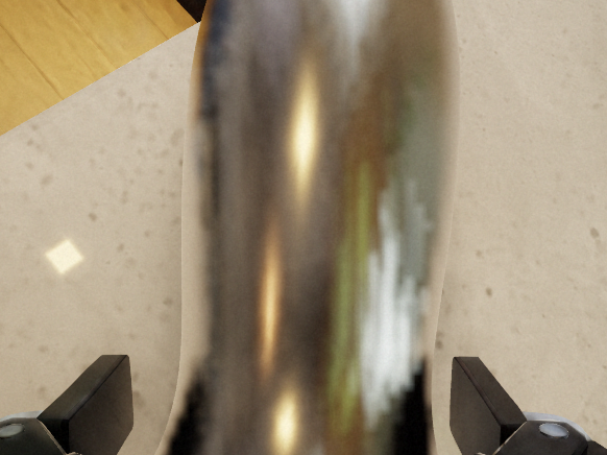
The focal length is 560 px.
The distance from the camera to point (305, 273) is 12.5 centimeters.
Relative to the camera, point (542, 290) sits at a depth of 21.5 centimeters.
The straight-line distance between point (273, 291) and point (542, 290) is 13.4 centimeters.
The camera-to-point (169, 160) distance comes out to 21.2 centimeters.
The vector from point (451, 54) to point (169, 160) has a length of 10.9 centimeters.
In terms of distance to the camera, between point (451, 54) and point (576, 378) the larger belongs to point (576, 378).
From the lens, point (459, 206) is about 22.2 centimeters away.
